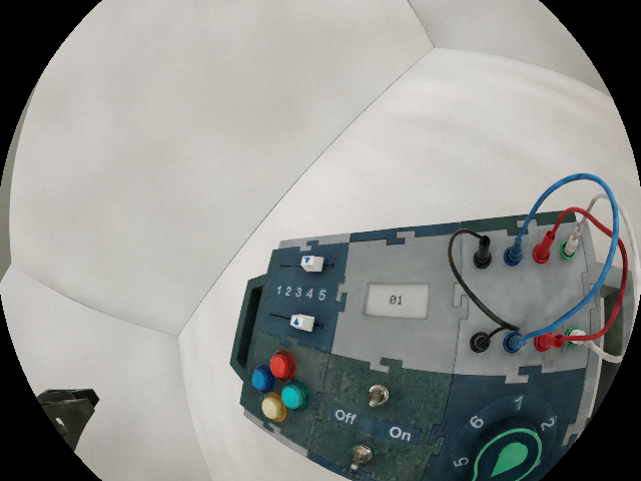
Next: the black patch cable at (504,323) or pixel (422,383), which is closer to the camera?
The black patch cable at (504,323).
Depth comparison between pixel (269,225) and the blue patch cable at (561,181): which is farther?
Pixel (269,225).
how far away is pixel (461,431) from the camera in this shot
About 0.085 m.
